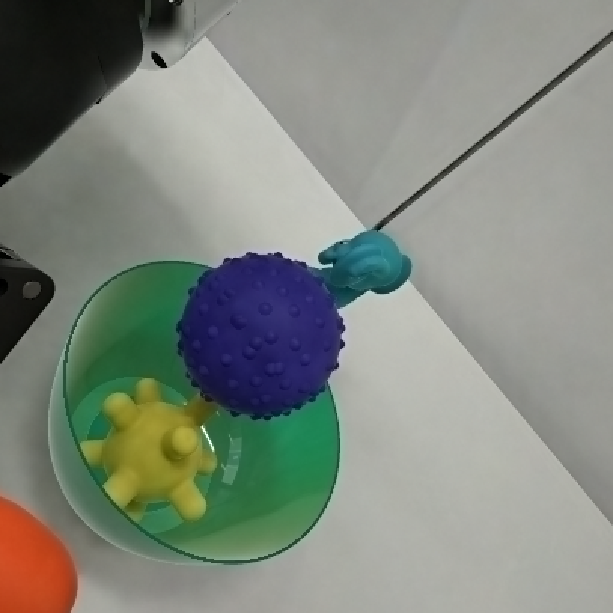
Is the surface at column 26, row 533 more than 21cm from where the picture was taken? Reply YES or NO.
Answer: NO
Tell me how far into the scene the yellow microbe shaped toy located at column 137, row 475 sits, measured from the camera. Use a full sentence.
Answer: In this image, the depth of the yellow microbe shaped toy located at column 137, row 475 is roughly 26.8cm.
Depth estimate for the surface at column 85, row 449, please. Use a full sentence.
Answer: The distance from the camera to the surface at column 85, row 449 comes out to 28.6cm.
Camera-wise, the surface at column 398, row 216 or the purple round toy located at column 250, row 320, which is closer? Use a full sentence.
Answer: Comparing how far the surface at column 398, row 216 and the purple round toy located at column 250, row 320 are from the camera, the nearer is the purple round toy located at column 250, row 320.
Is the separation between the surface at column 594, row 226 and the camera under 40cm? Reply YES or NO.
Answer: NO
